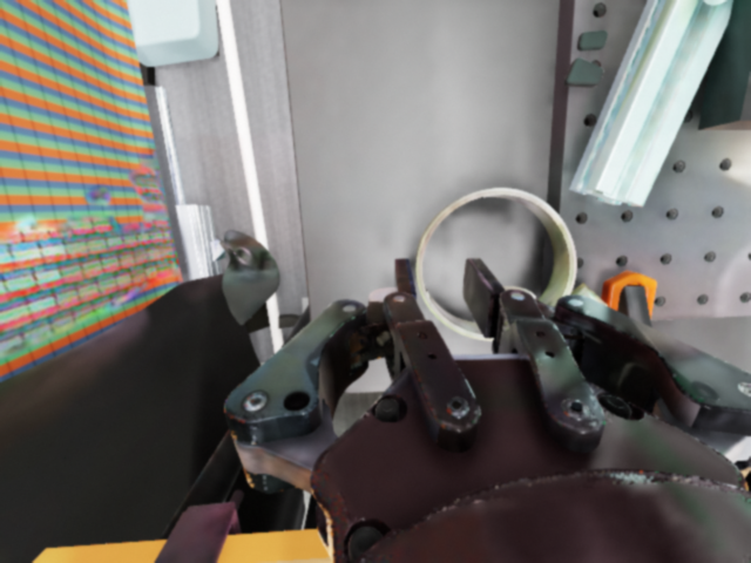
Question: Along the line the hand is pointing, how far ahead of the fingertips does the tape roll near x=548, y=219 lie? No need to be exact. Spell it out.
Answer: Two centimetres

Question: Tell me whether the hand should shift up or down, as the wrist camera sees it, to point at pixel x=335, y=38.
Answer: Up

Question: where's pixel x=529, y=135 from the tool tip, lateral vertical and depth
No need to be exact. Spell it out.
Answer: Six centimetres to the right, six centimetres up, six centimetres forward

